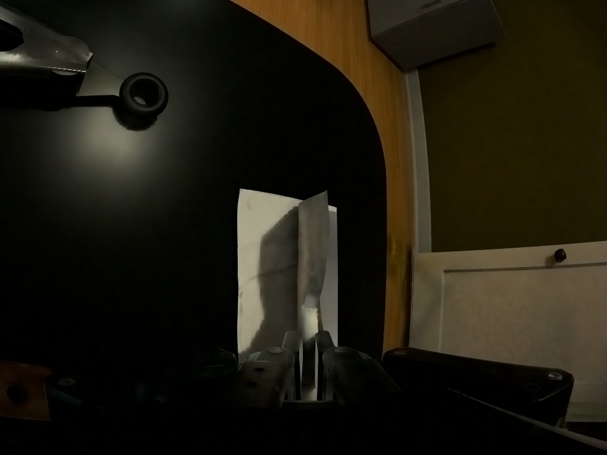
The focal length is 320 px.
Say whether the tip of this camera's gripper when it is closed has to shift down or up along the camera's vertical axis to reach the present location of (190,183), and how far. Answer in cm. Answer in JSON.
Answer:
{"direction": "up", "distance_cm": 7.9}

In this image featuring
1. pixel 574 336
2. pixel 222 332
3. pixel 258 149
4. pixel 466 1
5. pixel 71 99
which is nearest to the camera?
pixel 71 99

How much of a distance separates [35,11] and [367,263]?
26.4 centimetres

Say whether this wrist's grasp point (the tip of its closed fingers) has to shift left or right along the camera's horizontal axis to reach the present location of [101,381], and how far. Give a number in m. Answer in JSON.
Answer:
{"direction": "left", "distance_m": 0.049}

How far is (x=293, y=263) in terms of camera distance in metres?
0.181

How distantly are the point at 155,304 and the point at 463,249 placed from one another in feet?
6.227

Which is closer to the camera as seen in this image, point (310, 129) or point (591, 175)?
point (310, 129)

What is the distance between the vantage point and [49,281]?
0.303ft

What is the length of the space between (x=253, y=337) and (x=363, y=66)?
1889 mm

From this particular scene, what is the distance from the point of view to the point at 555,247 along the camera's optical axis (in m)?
1.278

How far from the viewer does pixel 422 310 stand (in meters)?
1.789

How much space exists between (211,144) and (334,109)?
0.370 ft

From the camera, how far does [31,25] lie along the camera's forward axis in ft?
0.232

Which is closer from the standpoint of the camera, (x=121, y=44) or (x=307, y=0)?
(x=121, y=44)

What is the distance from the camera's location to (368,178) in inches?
9.84

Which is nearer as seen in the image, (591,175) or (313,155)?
(313,155)

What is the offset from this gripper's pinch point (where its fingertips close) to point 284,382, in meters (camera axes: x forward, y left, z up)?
(-0.076, 0.006, 0.024)

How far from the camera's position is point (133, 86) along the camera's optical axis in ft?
0.371

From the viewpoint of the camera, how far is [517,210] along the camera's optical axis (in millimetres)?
1505

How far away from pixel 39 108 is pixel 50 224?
48 mm

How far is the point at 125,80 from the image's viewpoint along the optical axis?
0.364 ft

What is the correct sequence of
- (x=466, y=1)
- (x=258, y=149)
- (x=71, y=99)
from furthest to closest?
1. (x=466, y=1)
2. (x=258, y=149)
3. (x=71, y=99)

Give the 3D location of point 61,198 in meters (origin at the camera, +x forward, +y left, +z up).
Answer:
(0.098, 0.095, 0.011)

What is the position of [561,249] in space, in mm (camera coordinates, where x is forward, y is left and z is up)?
(1241, -1327, -111)

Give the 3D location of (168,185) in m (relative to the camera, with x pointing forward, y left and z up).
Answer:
(0.133, 0.061, 0.019)

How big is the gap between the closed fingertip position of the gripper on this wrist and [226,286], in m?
0.051

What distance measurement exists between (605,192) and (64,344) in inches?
78.88
